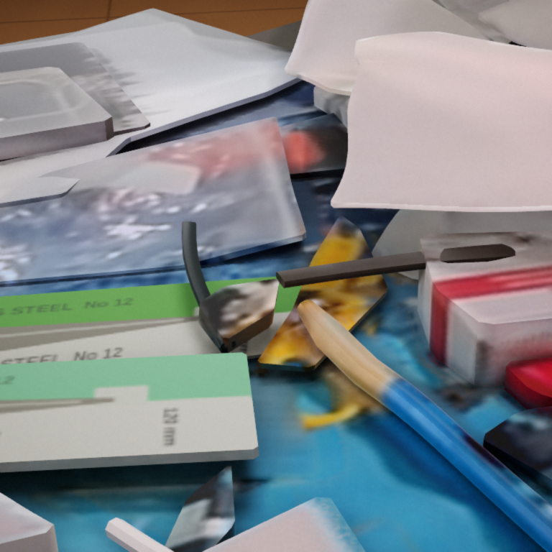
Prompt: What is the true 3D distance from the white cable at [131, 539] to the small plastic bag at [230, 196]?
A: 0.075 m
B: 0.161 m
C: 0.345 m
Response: B

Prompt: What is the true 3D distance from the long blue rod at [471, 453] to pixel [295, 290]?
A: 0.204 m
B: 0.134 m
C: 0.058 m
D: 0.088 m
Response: D

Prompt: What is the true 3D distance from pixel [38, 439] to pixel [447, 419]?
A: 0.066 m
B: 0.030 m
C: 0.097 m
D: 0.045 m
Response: C

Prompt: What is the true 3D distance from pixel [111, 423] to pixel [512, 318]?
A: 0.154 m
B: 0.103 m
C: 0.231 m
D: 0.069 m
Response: B

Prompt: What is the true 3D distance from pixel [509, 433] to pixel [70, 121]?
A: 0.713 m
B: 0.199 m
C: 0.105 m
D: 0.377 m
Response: B

